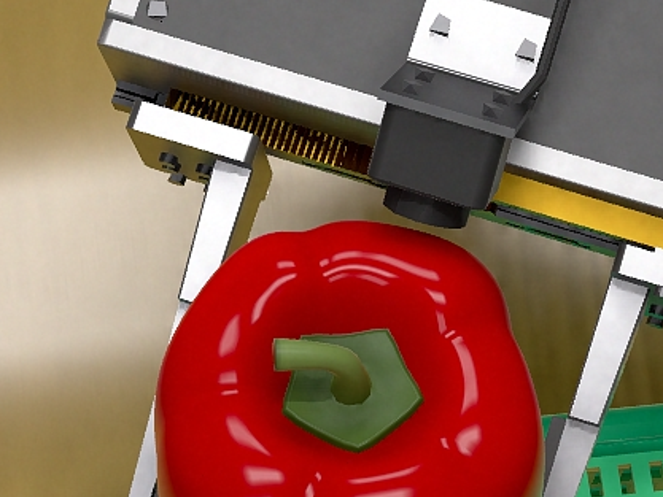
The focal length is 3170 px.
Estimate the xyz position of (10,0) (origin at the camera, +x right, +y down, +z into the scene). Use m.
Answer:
(-0.092, -0.071, 0.907)

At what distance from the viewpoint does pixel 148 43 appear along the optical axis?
0.642 m

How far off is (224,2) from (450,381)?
9.7cm

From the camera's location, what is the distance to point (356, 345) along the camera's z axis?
24.00 inches

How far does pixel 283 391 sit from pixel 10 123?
11.76 inches

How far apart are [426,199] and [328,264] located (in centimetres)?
2.3

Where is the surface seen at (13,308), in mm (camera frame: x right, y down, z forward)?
(-86, 16, 856)

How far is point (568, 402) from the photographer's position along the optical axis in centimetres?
84.1

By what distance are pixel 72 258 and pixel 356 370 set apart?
0.919ft

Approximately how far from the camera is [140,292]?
859 millimetres

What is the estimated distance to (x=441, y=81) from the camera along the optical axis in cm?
62.6

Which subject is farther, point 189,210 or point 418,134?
point 189,210

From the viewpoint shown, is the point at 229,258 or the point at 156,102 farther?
the point at 156,102

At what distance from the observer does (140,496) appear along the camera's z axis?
0.639 metres

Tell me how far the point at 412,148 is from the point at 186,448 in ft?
0.236

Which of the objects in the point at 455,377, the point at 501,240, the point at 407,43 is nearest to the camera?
the point at 455,377

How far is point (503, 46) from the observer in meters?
0.636

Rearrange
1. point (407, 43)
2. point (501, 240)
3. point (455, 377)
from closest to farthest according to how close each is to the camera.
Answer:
point (455, 377), point (407, 43), point (501, 240)

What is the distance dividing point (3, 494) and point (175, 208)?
0.317 feet

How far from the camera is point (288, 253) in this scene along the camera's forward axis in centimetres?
61.0

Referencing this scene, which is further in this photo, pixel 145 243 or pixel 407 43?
pixel 145 243

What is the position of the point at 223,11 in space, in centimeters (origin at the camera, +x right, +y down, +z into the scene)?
(-2.2, -4.8, 64.3)

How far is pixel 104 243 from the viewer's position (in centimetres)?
86.6
